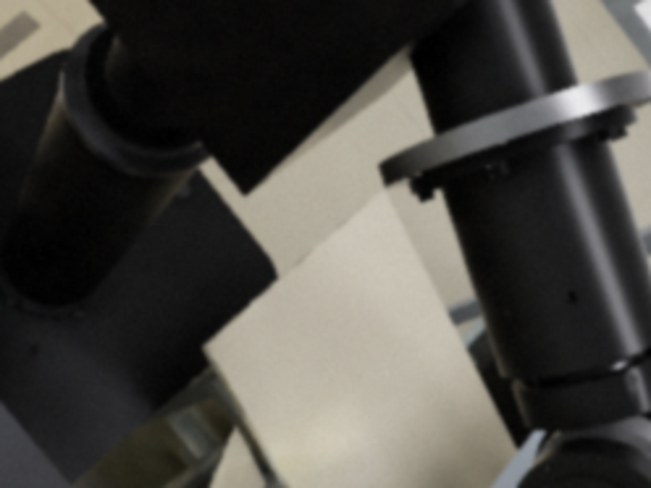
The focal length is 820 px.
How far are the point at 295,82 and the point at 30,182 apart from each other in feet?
1.841

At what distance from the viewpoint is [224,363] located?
3.493 feet

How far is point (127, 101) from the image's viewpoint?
72.1 cm

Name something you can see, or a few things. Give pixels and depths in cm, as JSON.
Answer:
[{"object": "cream board", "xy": [397, 434], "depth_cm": 114.5}]

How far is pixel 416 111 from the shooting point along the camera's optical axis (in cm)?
222.4

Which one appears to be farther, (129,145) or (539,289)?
(129,145)

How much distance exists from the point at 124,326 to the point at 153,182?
53.9cm

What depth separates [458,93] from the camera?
18.32 inches

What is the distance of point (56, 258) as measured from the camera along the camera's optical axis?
103.0 cm

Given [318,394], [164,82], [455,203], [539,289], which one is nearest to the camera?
[539,289]

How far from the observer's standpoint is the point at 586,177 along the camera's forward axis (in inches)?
17.71

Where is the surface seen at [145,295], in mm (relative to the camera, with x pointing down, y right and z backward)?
(82, -288, -1311)

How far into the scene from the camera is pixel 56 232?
0.958 m

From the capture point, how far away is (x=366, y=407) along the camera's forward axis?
44.72 inches

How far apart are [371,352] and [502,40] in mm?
763

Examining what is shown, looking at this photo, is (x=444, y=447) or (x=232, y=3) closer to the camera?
(x=232, y=3)

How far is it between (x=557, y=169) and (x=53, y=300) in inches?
36.42

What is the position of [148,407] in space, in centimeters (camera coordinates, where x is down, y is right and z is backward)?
(25.3, -27.3, -125.9)
